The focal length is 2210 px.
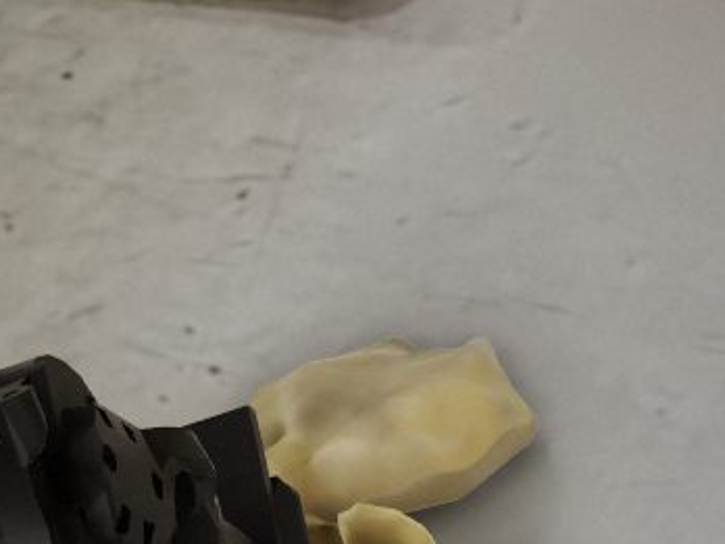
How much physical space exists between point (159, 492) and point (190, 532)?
3.3 centimetres

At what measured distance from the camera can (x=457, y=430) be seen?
2.347 ft

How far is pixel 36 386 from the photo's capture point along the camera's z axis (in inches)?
18.41

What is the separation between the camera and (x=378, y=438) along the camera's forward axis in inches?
28.26

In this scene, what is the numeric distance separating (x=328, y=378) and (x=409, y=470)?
0.131 ft

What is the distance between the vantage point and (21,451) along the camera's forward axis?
452mm

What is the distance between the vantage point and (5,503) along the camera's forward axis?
45.3 centimetres

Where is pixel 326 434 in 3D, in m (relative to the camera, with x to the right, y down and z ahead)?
(-0.012, 0.053, 0.721)

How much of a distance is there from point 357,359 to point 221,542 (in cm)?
21.5

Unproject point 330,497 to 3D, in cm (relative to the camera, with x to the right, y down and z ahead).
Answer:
(-1.1, 7.4, 73.1)

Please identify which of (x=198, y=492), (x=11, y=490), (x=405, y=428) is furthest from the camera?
(x=405, y=428)

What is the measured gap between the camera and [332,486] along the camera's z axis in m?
0.728

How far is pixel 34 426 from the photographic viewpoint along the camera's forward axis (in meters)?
0.453

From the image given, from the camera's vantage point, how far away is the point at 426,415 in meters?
0.712

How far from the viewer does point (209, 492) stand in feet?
1.724

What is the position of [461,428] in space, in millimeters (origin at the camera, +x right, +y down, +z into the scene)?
(32, 51, 716)

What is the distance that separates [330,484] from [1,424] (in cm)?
28.5

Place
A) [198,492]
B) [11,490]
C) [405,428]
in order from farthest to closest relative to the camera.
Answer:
[405,428], [198,492], [11,490]

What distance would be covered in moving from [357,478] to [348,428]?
17 millimetres

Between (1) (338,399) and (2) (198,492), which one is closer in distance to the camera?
(2) (198,492)

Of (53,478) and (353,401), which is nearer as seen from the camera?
(53,478)

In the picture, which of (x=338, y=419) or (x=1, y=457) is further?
(x=338, y=419)
